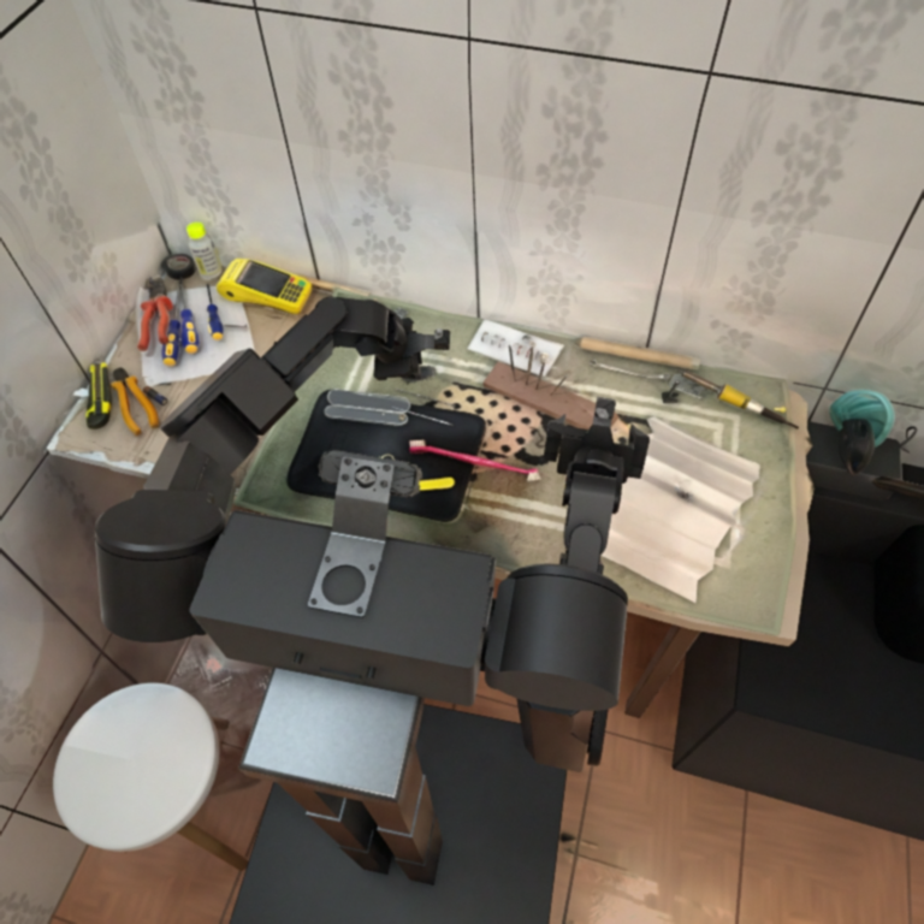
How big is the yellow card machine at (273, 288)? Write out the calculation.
True size ≈ 17.0 cm
Edge pixels: (222, 275), (309, 297)
Apparent size = √((309 − 222)² + (297 − 275)²) = 90 px
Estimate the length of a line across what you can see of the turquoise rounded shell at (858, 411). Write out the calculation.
True size ≈ 10.6 cm
Edge pixels: (835, 401), (892, 426)
Apparent size = √((892 − 835)² + (426 − 401)²) = 62 px
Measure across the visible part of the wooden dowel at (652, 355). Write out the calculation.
True size ≈ 23.2 cm
Edge pixels: (575, 341), (699, 364)
Apparent size = √((699 − 575)² + (364 − 341)²) = 126 px
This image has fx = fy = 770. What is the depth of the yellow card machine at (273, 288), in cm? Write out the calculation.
Distance = focal length × true size / apparent size = 770 × 17.0 / 90 = 145.4 cm
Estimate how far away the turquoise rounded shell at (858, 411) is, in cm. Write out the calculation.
Distance = focal length × true size / apparent size = 770 × 10.6 / 62 = 131.6 cm
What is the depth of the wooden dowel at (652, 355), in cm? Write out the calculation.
Distance = focal length × true size / apparent size = 770 × 23.2 / 126 = 141.8 cm
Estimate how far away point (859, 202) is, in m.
1.100
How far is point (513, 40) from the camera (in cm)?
104.7
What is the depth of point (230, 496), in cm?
91.8
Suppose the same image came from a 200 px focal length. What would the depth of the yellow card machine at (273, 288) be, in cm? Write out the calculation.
Distance = focal length × true size / apparent size = 200 × 17.0 / 90 = 37.8 cm
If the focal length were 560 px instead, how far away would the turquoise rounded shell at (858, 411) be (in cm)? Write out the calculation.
Distance = focal length × true size / apparent size = 560 × 10.6 / 62 = 95.7 cm
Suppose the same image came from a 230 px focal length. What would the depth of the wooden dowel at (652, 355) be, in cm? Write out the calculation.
Distance = focal length × true size / apparent size = 230 × 23.2 / 126 = 42.3 cm
